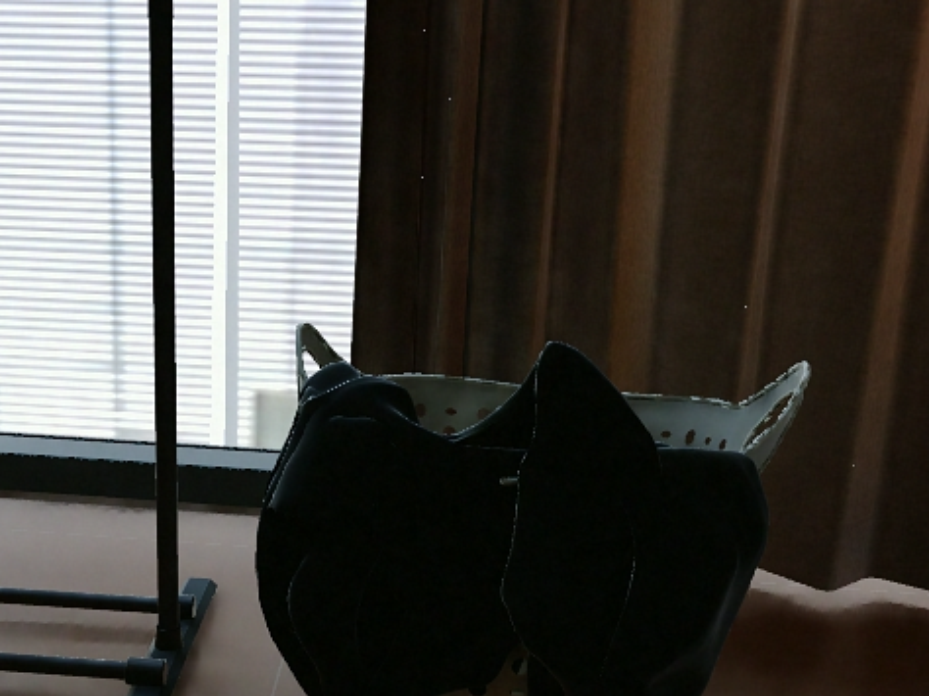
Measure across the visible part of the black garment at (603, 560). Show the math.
Physical span ~ 19.8 cm
Edge pixels: (485, 486), (726, 637)
Apparent span = sqrt((726 - 485)**2 + (637 - 486)**2) = 284 px
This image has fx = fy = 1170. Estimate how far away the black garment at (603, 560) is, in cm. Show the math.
Depth = focal length * physical span / apparent span = 1170 * 19.8 / 284 = 81.6 cm
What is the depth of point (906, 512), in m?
1.39
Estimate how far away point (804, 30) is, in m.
1.32
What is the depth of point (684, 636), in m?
0.75
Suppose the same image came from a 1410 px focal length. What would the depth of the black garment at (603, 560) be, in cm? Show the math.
Depth = focal length * physical span / apparent span = 1410 * 19.8 / 284 = 98.3 cm
